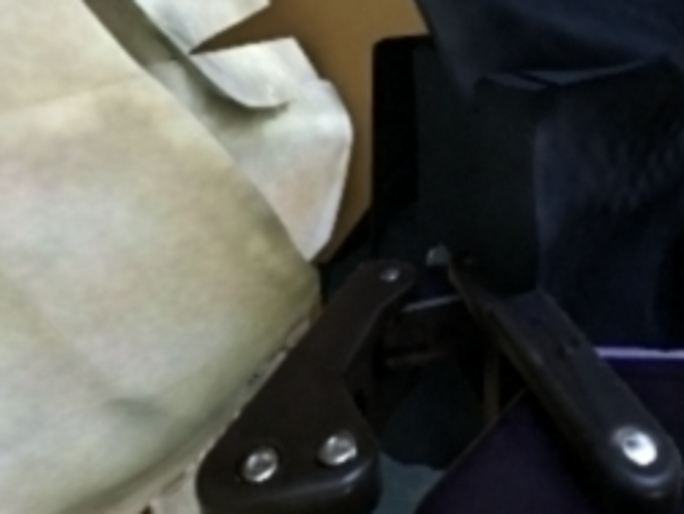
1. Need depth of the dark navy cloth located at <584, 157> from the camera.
0.095 m.
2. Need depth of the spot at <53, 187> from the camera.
0.199 m.
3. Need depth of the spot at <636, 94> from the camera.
0.089 m.
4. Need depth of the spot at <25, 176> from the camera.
0.196 m.
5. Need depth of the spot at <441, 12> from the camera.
0.097 m.
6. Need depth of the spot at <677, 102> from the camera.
0.095 m.
